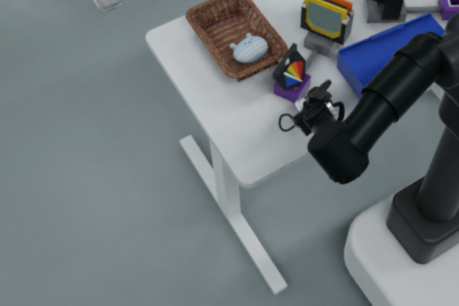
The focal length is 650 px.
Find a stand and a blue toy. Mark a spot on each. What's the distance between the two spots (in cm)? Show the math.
Stand: pixel (311, 40), depth ~ 188.2 cm
Blue toy: pixel (243, 53), depth ~ 182.1 cm
Offset in the image plane ~ 19.7 cm
Depth offset = 188.2 - 182.1 = 6.1 cm
Straight-line distance = sqrt(offset in the image plane**2 + depth offset**2) = sqrt(19.7**2 + 6.1**2) = 20.6 cm
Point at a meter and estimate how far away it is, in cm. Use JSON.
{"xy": [291, 70], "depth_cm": 176.0}
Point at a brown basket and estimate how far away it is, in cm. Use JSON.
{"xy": [224, 66], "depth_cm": 180.0}
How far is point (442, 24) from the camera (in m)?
1.974
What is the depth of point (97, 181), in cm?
252.8
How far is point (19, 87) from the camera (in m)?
2.792
